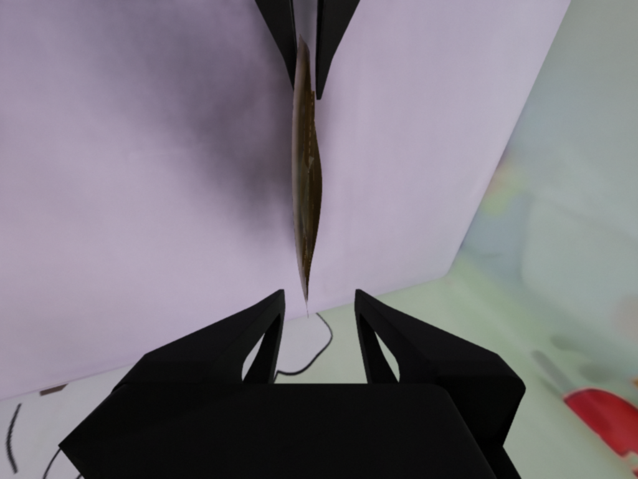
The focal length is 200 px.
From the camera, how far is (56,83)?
0.524ft

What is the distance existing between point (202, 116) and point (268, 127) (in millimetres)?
62

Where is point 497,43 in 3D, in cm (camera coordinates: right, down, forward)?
(20.8, -22.8, 23.5)

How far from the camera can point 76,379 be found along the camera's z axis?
13.19 inches

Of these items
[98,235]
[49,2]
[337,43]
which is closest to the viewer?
[337,43]

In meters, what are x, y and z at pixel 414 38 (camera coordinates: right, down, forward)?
(0.099, -0.209, 0.210)

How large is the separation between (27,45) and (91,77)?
0.034 metres

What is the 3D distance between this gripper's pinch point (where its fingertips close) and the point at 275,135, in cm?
18.7

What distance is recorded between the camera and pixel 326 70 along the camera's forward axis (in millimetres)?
132

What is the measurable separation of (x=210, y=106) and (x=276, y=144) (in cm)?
6.9

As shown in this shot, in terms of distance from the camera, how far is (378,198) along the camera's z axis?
1.005 feet

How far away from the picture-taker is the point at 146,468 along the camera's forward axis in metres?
0.032

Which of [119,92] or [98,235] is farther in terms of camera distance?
[98,235]

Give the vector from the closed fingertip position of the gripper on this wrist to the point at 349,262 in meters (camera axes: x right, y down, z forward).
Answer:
(0.054, 0.007, 0.244)

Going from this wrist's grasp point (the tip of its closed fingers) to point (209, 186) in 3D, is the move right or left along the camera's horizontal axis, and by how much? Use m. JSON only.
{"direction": "left", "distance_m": 0.127}

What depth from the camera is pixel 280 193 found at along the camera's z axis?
0.259 meters

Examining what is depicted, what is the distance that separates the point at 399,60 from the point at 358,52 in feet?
0.159

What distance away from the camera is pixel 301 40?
0.101 m

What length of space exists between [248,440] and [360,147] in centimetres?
27.6

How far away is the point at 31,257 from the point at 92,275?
0.051 metres

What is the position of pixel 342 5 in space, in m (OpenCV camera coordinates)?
(0.012, -0.114, 0.098)

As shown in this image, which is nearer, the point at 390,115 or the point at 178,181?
the point at 178,181

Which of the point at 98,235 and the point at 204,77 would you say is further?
the point at 98,235

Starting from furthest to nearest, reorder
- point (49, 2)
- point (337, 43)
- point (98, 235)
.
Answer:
point (98, 235) > point (49, 2) > point (337, 43)

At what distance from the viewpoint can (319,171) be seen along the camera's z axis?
0.176 m

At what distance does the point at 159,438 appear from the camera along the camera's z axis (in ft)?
0.114

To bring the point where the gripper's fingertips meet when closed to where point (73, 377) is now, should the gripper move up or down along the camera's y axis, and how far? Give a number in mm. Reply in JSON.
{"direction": "down", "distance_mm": 191}
